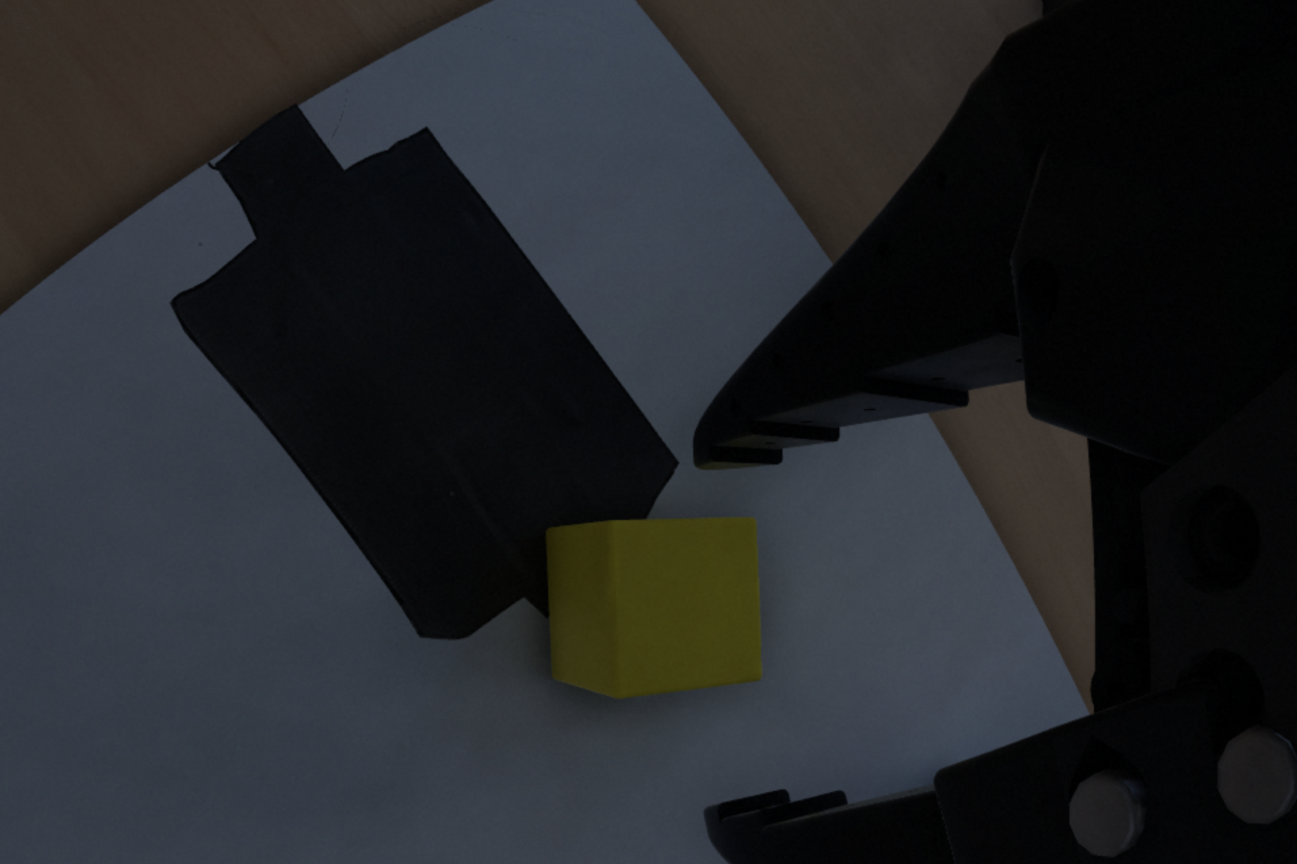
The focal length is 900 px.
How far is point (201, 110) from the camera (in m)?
0.13
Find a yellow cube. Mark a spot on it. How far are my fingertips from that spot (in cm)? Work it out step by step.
Where the fingertips would meet: at (708, 596), depth ~ 12.0 cm
Yellow cube: at (681, 629), depth ~ 12.7 cm
Ahead = object depth - fingertip depth = 12.7 - 12.0 = 0.7 cm
Right of the fingertips ~ -0.3 cm
Down from the fingertips ~ 0.5 cm
Total distance = sqrt(ahead**2 + right**2 + down**2) = sqrt(0.7**2 + (-0.3)**2 + 0.5**2) = 0.9 cm
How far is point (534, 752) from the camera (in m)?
0.14
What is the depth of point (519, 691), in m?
0.14
